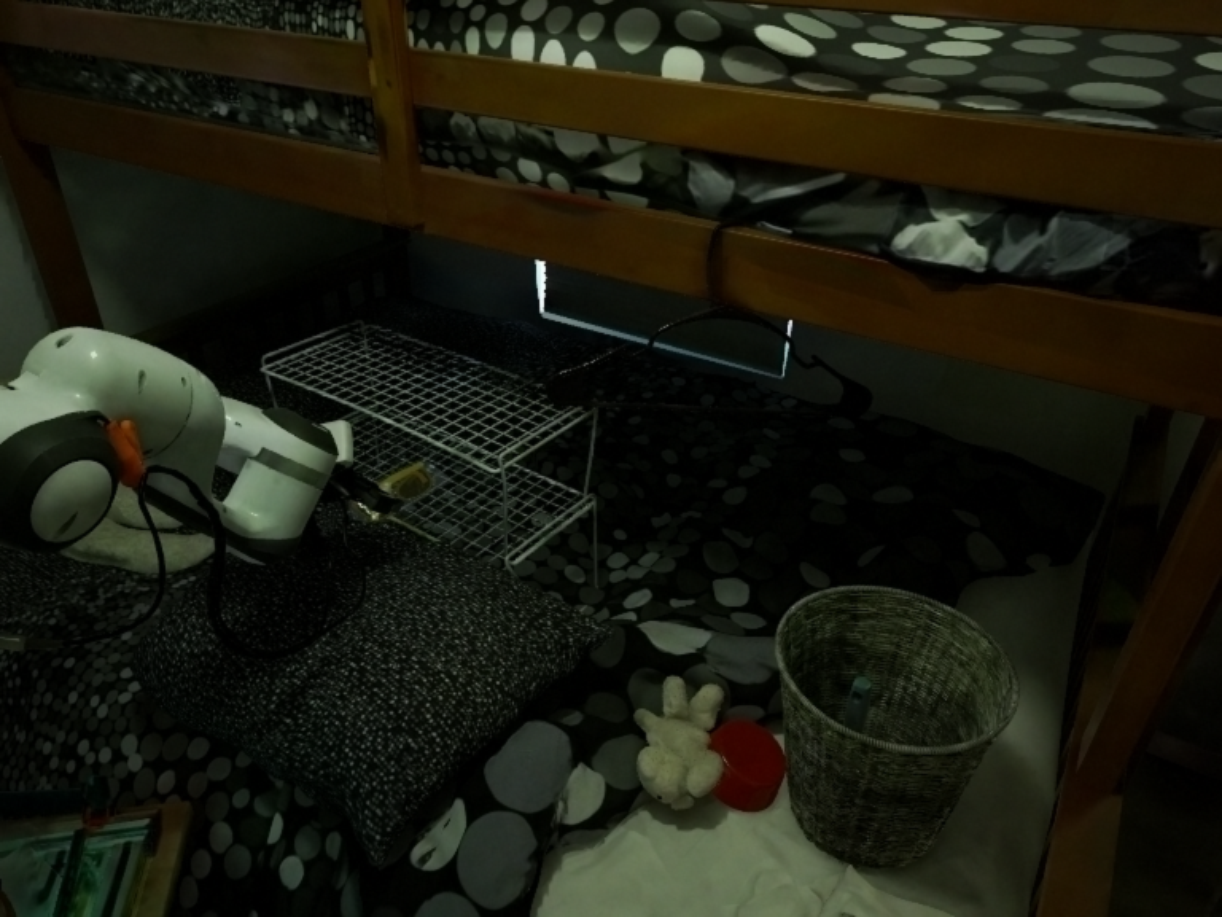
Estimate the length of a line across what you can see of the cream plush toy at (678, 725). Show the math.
Actual size ≈ 17.3 cm
Edge pixels: (678, 677), (678, 810)
Apparent size = 810 - 677 = 133 px
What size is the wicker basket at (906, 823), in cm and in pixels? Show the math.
Actual size ≈ 34.2 cm
Edge pixels: (889, 587), (914, 860)
Apparent size = √((914 - 889)² + (860 - 587)²) = 274 px
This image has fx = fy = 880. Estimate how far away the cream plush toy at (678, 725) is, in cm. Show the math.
Distance = focal length · actual size / apparent size = 880 · 17.3 / 133 = 114.5 cm
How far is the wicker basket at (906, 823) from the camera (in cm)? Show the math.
Distance = focal length · actual size / apparent size = 880 · 34.2 / 274 = 109.8 cm
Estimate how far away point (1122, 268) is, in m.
0.816
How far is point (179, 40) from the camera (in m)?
1.328
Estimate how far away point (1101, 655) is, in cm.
124.9
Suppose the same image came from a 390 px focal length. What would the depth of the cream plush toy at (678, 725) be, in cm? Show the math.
Distance = focal length · actual size / apparent size = 390 · 17.3 / 133 = 50.7 cm
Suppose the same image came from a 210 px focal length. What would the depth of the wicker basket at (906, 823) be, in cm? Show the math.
Distance = focal length · actual size / apparent size = 210 · 34.2 / 274 = 26.2 cm
